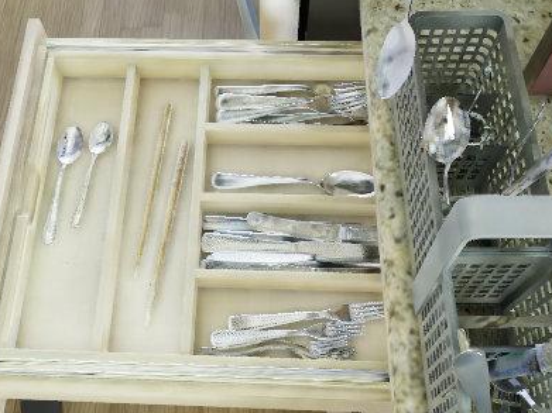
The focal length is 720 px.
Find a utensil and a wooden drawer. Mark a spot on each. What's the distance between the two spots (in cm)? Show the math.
Utensil: pixel (225, 100), depth ≈ 94.9 cm
Wooden drawer: pixel (14, 333), depth ≈ 81.4 cm
Gap in the image plane ≈ 35.5 cm
Depth gap = 94.9 - 81.4 = 13.5 cm
Straight-line distance = sqrt(gap in the image plane^2 + depth gap^2) = sqrt(35.5^2 + 13.5^2) = 38.0 cm
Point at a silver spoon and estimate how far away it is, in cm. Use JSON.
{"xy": [400, 58], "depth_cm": 64.1}
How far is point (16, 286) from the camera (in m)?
0.816
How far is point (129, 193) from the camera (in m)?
0.900
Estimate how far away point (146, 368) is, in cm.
75.3
